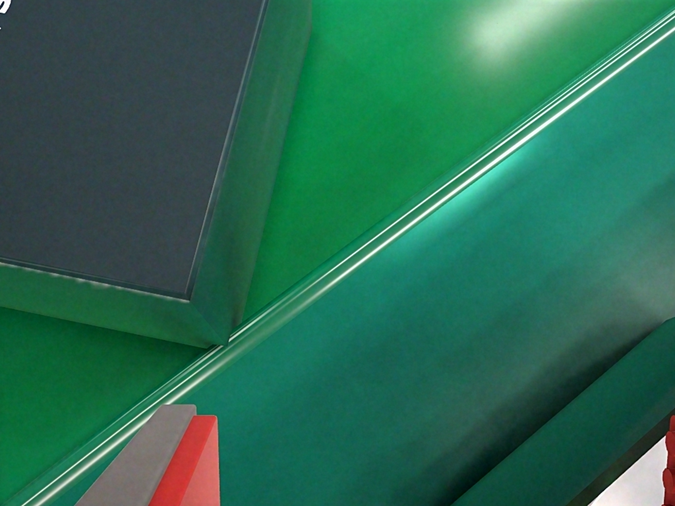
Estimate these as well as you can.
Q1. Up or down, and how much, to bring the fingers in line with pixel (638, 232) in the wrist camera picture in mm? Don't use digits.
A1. eighteen millimetres up

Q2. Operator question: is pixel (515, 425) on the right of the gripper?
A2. yes

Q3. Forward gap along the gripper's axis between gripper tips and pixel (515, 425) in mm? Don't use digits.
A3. eighty-eight millimetres

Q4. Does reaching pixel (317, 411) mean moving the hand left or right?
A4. left

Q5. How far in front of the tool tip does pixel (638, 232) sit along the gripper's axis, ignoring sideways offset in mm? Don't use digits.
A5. one hundred twelve millimetres

